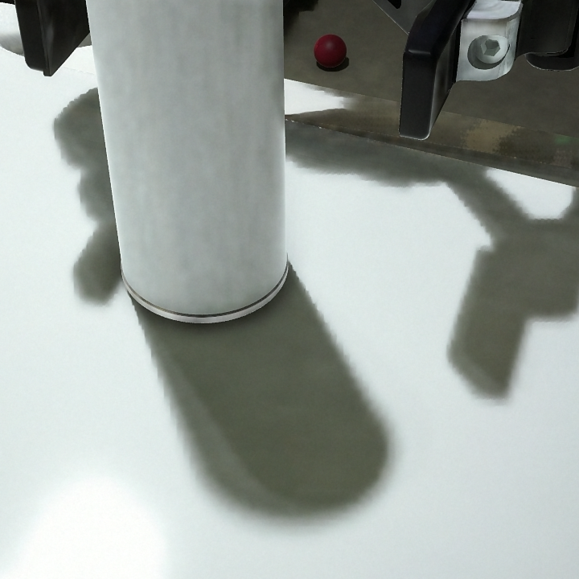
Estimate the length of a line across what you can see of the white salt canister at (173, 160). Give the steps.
Physical size ≈ 3.9 cm
Edge pixels: (107, 162), (285, 159)
Apparent size = √((285 − 107)² + (162 − 159)²) = 178 px
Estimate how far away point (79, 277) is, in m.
0.302
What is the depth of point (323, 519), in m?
0.249
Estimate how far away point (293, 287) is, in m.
0.298
